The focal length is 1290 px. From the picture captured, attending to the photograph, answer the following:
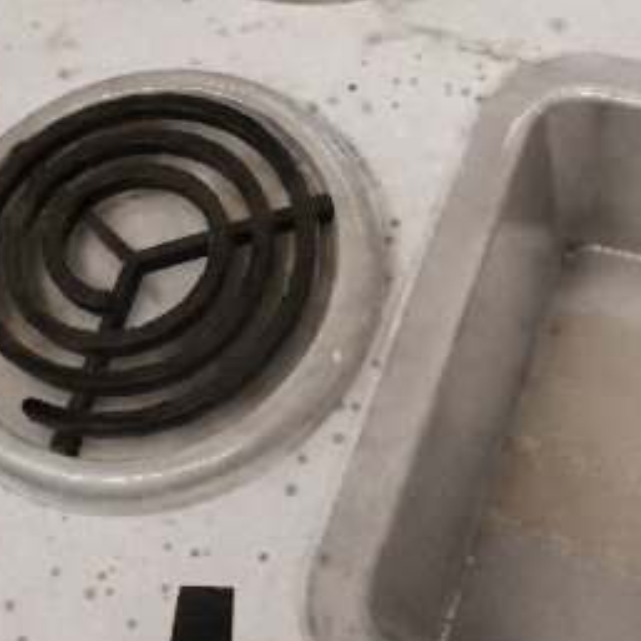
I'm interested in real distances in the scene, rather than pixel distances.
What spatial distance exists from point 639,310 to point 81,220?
0.172 metres

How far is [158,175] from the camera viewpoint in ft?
1.156

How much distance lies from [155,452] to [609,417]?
14.1cm

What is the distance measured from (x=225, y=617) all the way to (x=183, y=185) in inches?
8.56

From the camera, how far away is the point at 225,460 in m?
0.321

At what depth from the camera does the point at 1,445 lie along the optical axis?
0.331m

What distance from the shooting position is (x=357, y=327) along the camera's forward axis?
0.331 metres

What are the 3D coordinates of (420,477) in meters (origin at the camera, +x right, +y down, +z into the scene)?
(0.025, 0.039, 0.330)

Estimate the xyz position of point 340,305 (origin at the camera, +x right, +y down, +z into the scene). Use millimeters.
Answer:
(5, -4, 333)

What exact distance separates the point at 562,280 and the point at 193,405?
0.473 feet

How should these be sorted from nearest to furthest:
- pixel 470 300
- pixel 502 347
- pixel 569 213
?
pixel 470 300 → pixel 502 347 → pixel 569 213

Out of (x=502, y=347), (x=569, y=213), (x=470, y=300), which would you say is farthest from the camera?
(x=569, y=213)

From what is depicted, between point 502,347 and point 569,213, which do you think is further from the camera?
point 569,213

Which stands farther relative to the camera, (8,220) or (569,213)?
(569,213)

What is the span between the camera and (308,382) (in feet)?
1.067

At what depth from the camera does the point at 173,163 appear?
0.367m

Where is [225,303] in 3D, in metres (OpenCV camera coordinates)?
(-0.025, -0.005, 0.345)

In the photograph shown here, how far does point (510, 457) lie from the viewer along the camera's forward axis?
390 mm

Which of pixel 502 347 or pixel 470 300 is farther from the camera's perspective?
pixel 502 347

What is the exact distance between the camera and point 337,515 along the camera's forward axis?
321 mm

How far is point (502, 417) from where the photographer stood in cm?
39.0

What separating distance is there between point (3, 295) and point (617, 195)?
183mm

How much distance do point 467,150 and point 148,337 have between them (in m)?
0.103
